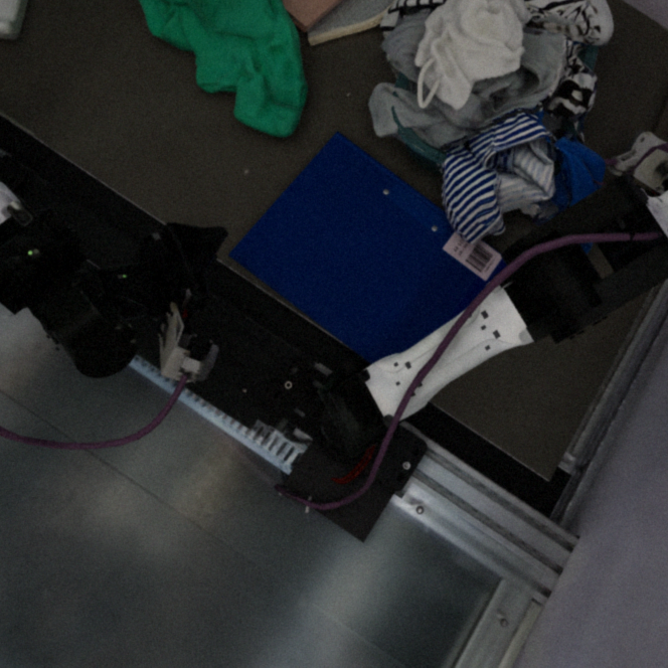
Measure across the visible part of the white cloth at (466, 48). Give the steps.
Physical span: about 12.9 cm
Opposite edges: (421, 39), (520, 60)
Apparent span = sqrt((520 - 421)^2 + (60 - 39)^2) = 101 px
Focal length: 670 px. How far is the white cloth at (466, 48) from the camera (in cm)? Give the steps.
Depth = focal length * physical span / apparent span = 670 * 12.9 / 101 = 85.6 cm
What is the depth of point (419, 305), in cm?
88.4
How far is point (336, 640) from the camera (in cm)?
76.2
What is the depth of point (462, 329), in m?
0.61
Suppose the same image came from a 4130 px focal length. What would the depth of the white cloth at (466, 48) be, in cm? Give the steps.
Depth = focal length * physical span / apparent span = 4130 * 12.9 / 101 = 527.5 cm
